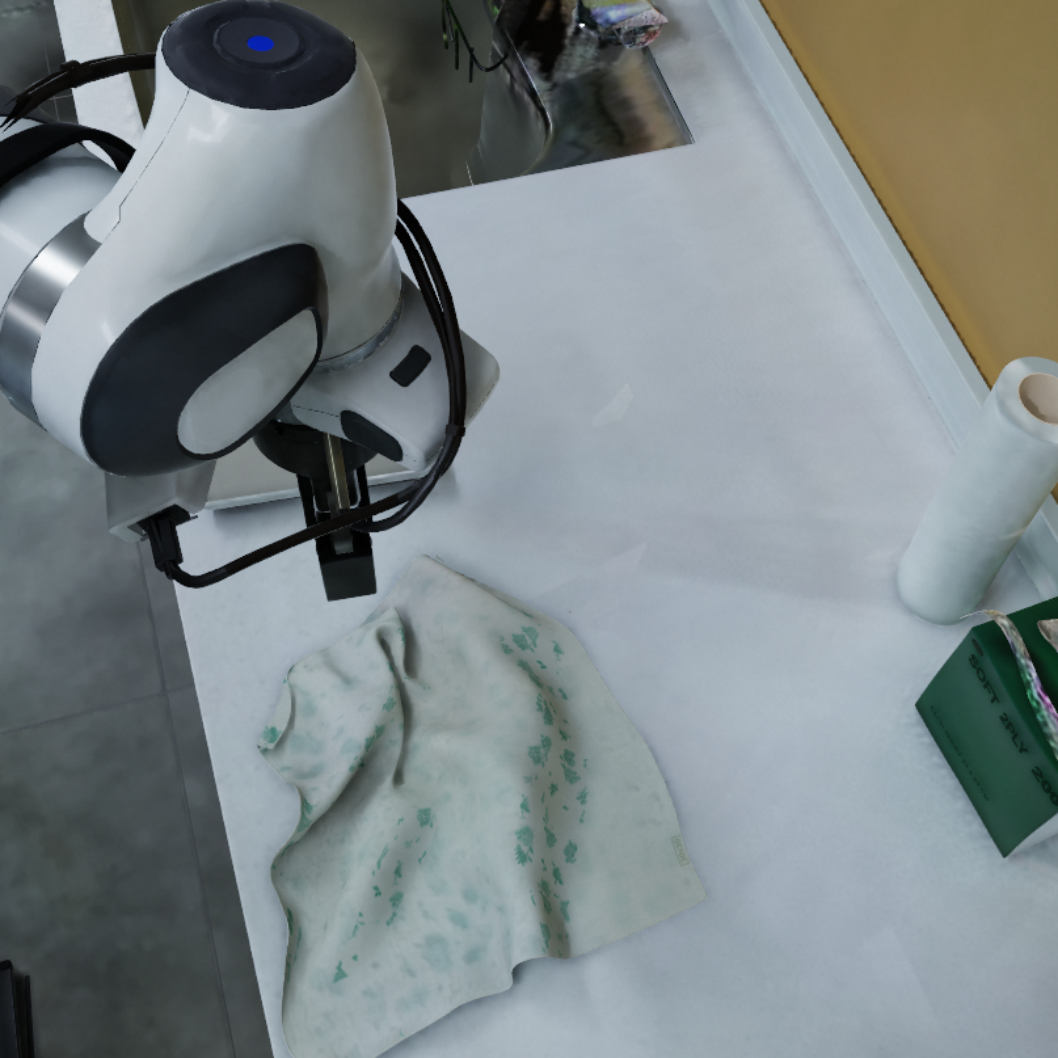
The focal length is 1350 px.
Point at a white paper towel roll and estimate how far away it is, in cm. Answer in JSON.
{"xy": [1012, 484], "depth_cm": 81.4}
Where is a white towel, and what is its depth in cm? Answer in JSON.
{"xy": [454, 865], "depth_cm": 85.6}
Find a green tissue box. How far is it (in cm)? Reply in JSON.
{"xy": [1040, 742], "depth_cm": 79.2}
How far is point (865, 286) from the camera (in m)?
1.118
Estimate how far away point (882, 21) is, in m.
1.047
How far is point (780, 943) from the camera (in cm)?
84.5
